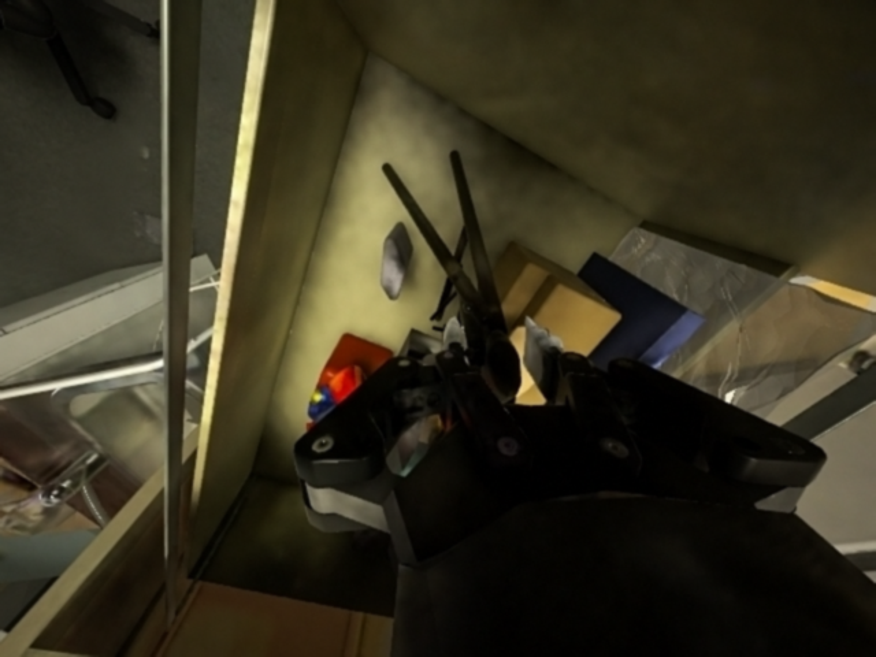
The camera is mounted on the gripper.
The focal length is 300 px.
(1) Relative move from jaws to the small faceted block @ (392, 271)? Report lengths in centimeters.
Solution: left: 7.3 cm, up: 1.9 cm, forward: 11.0 cm
